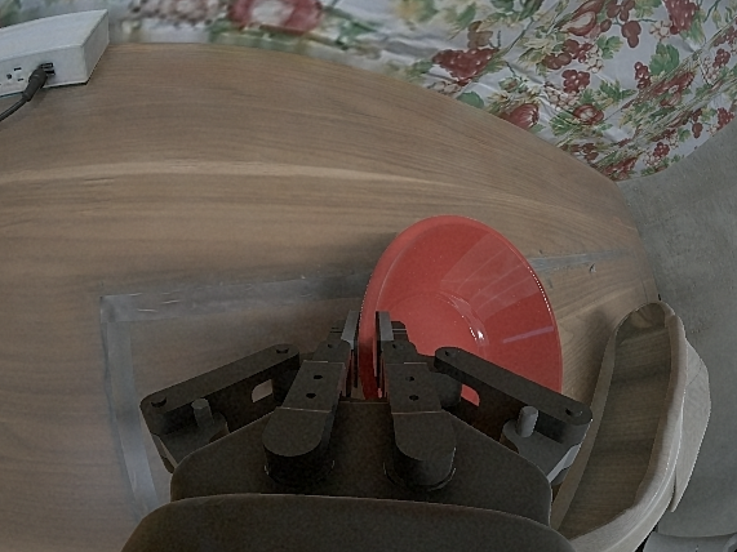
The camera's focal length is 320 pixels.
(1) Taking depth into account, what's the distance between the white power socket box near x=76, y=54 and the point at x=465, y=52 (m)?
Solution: Approx. 0.422 meters.
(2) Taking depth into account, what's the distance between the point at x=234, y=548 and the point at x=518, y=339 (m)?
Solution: Approx. 0.231 meters.
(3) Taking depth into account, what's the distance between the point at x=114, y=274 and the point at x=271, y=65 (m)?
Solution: Approx. 0.252 meters.
